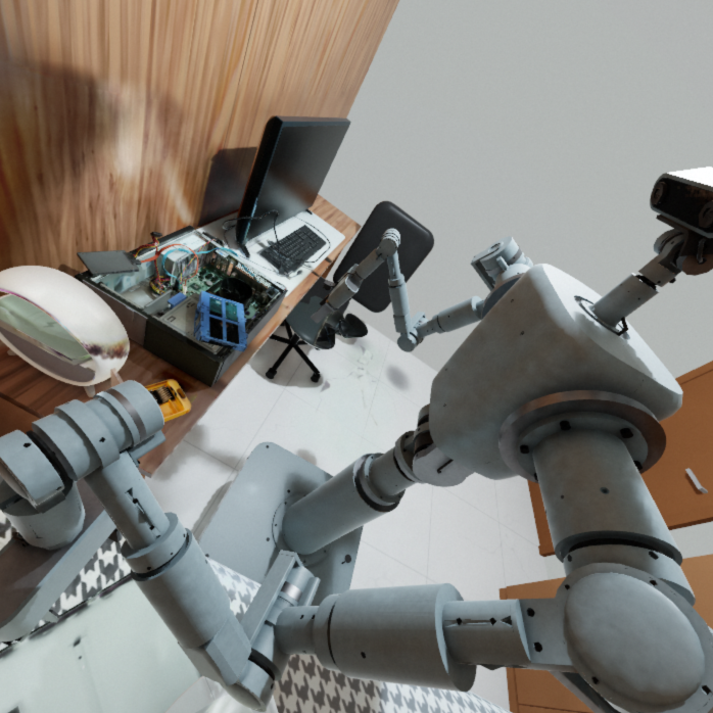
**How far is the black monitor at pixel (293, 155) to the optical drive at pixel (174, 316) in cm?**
75.2 cm

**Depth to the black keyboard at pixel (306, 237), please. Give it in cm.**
153.6 cm

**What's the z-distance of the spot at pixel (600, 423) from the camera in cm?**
34.9 cm

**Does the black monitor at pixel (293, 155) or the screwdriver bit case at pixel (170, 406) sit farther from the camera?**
the black monitor

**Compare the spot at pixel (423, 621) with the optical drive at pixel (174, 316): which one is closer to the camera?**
the spot at pixel (423, 621)

